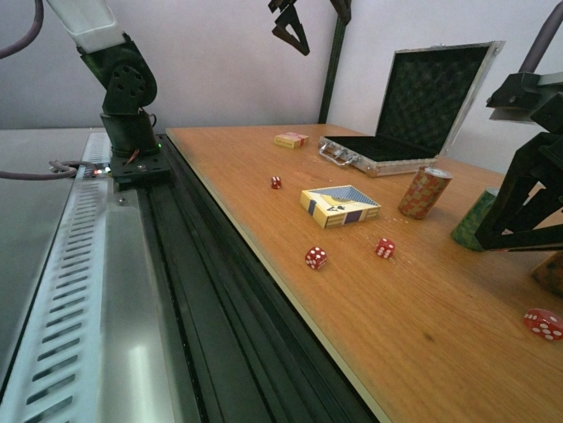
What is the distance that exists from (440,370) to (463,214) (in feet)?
0.910

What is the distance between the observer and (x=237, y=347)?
0.124 metres

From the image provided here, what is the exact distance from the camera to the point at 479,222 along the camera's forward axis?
0.708 ft

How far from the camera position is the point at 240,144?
1.623 ft

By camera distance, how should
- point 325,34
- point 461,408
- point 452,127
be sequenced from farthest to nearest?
point 325,34
point 452,127
point 461,408

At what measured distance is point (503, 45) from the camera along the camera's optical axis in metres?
0.330

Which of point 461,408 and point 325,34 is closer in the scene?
point 461,408

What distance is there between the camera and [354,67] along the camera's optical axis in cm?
75.3

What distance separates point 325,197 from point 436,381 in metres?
0.194

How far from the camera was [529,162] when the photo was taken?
0.117 m

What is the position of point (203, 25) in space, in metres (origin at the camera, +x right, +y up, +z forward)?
(-0.216, 0.517, 0.520)

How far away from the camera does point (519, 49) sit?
0.440 metres

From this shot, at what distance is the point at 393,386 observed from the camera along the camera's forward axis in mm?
115

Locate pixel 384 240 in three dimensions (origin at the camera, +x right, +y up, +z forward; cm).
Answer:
(11.2, -3.1, 20.4)

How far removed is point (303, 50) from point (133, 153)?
0.372 meters

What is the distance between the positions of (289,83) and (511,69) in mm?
626

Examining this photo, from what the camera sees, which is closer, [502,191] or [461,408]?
[461,408]
